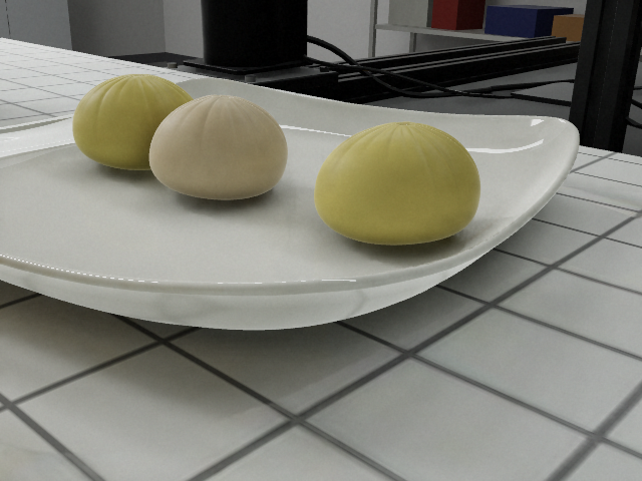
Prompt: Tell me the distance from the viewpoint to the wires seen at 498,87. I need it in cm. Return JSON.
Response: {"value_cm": 78}

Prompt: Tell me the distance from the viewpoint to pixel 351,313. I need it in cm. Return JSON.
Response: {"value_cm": 17}

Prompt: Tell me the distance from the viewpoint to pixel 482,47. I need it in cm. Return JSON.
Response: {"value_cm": 101}

